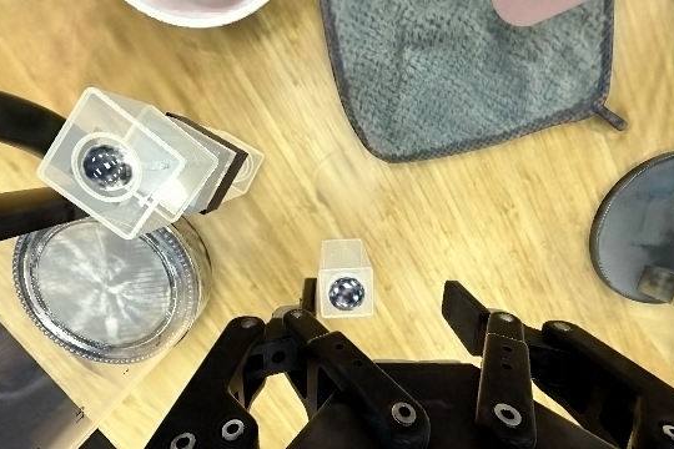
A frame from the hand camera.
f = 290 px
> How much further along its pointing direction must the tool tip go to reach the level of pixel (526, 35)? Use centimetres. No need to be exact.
10 centimetres forward.
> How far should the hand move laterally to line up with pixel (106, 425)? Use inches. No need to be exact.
Approximately 11 inches left.
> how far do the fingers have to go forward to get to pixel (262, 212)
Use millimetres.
110 millimetres in the pointing direction.
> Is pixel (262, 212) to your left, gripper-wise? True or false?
True
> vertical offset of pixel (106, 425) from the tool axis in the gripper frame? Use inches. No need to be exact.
Move 9 inches down.
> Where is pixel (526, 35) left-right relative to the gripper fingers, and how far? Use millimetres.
I'd say 129 millimetres right.
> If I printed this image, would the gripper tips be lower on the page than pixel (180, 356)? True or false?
False.
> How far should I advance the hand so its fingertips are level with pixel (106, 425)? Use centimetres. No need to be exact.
Pixel (106, 425) is 11 centimetres ahead.
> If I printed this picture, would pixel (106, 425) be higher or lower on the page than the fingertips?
Pixel (106, 425) is lower in the picture.
